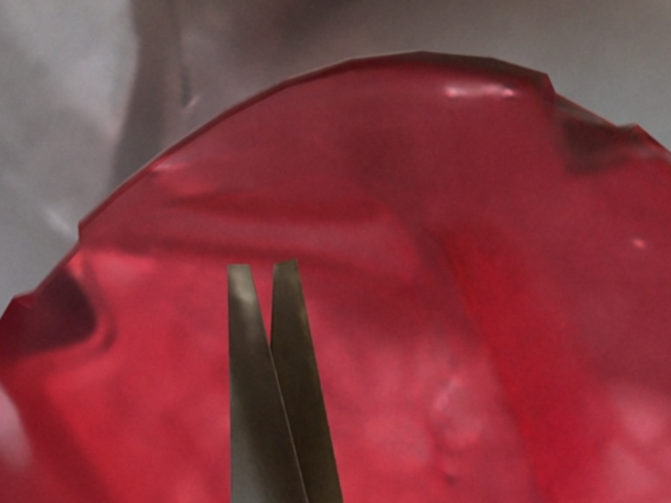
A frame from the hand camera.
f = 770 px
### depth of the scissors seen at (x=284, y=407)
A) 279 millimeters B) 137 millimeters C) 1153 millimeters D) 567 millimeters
B) 137 millimeters

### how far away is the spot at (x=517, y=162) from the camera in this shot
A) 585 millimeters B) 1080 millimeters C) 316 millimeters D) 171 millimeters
C) 316 millimeters

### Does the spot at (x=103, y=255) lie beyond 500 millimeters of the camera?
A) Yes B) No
B) No

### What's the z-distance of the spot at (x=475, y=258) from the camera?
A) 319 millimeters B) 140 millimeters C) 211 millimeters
A) 319 millimeters

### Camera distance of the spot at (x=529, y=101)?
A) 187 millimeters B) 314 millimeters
B) 314 millimeters

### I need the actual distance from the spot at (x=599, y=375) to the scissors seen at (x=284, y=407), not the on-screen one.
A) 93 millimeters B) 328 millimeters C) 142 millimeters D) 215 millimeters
D) 215 millimeters

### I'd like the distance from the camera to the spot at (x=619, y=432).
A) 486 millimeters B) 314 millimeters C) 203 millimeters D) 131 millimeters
B) 314 millimeters

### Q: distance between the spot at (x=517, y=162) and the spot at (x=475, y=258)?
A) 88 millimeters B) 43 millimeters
B) 43 millimeters

